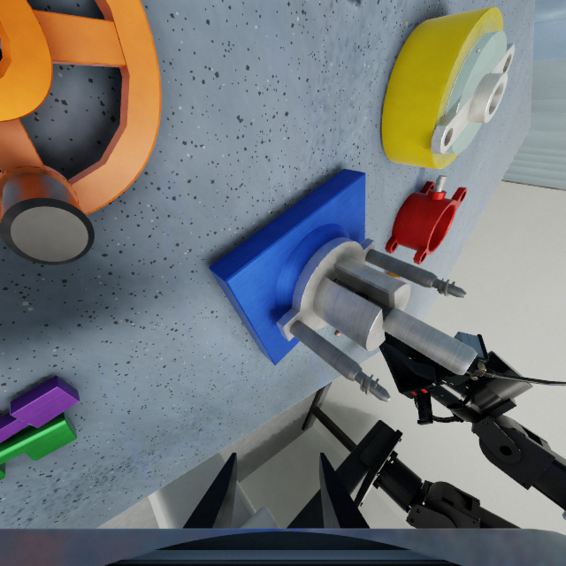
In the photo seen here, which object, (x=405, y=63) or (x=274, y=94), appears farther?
(x=405, y=63)

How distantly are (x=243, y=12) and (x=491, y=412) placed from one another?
1.733 feet

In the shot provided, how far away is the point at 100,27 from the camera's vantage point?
7.3 cm

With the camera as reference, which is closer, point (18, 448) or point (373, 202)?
point (18, 448)

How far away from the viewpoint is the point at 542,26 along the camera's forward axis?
0.403 meters

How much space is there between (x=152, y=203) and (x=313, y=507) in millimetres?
458

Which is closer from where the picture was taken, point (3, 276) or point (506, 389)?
point (3, 276)

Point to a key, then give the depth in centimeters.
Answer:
[27, 404], 11.9 centimeters

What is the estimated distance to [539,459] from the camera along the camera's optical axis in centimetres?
33.3

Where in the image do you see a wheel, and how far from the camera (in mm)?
(31, 41), 63 mm

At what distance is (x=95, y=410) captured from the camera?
0.155m

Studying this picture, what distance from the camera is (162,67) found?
0.106 meters

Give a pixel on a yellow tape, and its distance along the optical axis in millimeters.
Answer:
[441,37], 177 millimeters

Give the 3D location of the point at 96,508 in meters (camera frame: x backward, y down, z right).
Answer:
(-0.193, 0.174, -0.144)

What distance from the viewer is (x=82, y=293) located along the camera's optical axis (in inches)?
4.83

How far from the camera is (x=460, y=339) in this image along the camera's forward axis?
0.347 m

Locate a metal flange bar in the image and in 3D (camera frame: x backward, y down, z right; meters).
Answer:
[485,78], at (-0.190, -0.156, 0.154)

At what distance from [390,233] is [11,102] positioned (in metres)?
0.350

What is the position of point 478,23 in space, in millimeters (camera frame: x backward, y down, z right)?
(-169, -176, 132)

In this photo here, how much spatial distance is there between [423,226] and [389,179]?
76 mm

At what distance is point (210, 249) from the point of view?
0.160 meters
